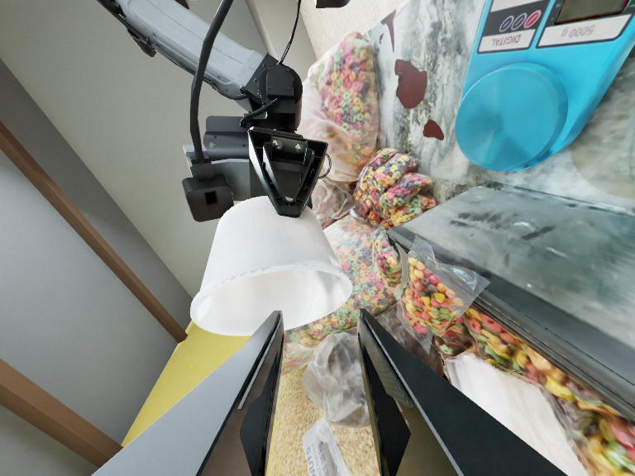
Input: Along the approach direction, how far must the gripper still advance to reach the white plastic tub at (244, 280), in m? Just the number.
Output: 0.075
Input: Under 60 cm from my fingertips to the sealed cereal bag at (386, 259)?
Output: Yes
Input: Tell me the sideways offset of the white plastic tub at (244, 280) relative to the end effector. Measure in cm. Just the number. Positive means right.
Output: -7.1
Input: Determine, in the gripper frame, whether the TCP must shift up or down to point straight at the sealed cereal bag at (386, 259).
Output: down
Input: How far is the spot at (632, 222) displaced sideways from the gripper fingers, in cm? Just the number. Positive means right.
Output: +34.4
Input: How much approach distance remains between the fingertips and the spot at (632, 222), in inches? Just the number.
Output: 5.0
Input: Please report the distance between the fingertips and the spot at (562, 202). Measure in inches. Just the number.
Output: 14.9
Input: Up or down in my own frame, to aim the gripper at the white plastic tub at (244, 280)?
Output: down
